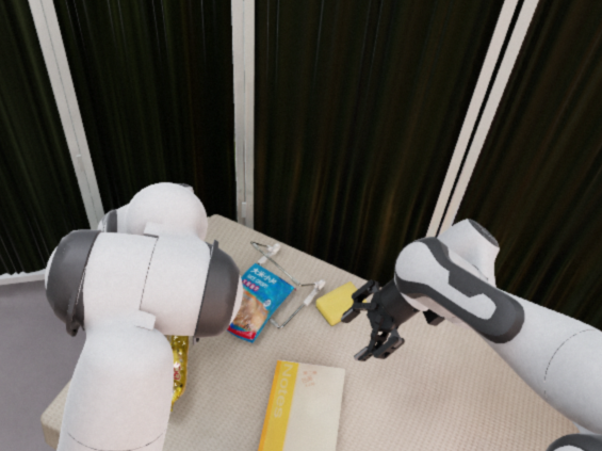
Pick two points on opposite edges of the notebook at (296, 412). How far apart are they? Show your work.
Actual span ≈ 14.9 cm
Edges: (267, 407), (338, 419)
Span in pixels = √((338 - 267)² + (419 - 407)²) = 72 px
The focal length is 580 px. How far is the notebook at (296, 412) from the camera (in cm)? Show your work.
Distance from the camera = focal length × actual span / span in pixels = 580 × 14.9 / 72 = 120.0 cm
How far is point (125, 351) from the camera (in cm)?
58.8
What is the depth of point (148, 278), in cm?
63.6
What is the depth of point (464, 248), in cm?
95.7
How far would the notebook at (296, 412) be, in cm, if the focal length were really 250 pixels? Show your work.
Distance from the camera = focal length × actual span / span in pixels = 250 × 14.9 / 72 = 51.7 cm
